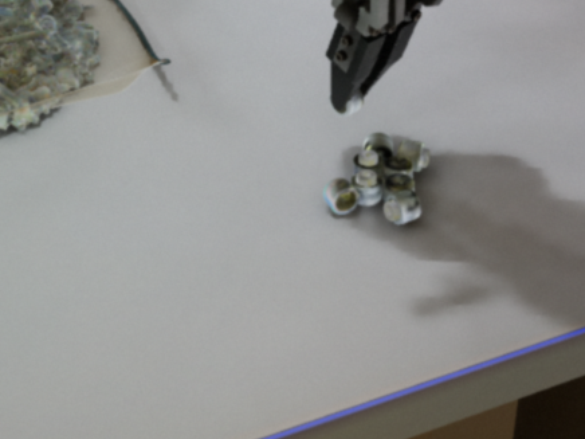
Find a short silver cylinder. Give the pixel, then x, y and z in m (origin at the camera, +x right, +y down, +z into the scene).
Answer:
(407, 208), at (0.053, -0.005, 0.550)

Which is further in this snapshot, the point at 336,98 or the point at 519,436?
the point at 519,436

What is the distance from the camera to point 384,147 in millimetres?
587

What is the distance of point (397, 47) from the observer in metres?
0.562

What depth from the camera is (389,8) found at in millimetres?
513

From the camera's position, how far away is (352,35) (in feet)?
1.776

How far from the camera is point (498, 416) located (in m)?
0.725

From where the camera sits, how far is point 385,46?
56.2cm

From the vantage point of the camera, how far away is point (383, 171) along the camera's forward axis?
22.90 inches

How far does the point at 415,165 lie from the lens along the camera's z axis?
586 millimetres

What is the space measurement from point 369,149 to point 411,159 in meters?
0.021

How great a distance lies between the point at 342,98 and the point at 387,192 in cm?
5.2

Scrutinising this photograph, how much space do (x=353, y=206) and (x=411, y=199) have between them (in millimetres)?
29

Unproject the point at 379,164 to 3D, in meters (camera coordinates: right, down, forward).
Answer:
(0.042, -0.027, 0.578)

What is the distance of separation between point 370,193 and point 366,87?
2.24 inches

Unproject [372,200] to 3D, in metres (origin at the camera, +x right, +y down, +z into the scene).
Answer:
(0.038, -0.009, 0.566)
